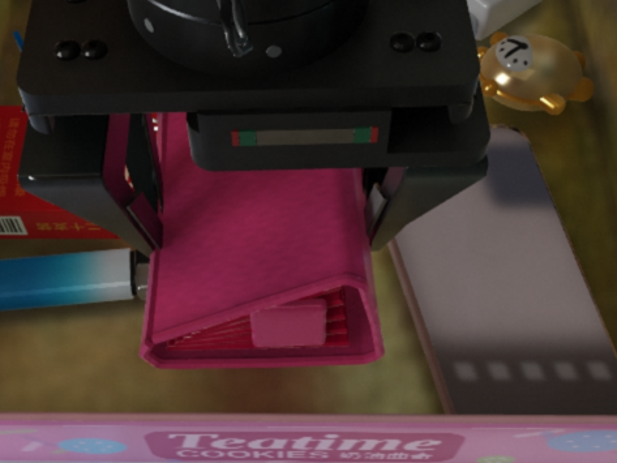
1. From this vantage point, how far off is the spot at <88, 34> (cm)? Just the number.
20.4
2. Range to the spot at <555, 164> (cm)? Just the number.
41.6
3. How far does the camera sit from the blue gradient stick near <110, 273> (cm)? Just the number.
36.6
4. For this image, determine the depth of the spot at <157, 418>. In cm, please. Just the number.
28.5
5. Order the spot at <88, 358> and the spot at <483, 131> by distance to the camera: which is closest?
spot at <483, 131>
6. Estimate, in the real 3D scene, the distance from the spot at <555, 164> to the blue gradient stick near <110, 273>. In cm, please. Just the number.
20.6
